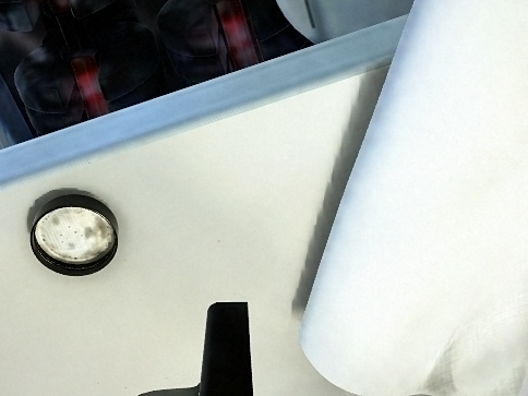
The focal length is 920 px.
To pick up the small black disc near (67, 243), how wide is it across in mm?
51

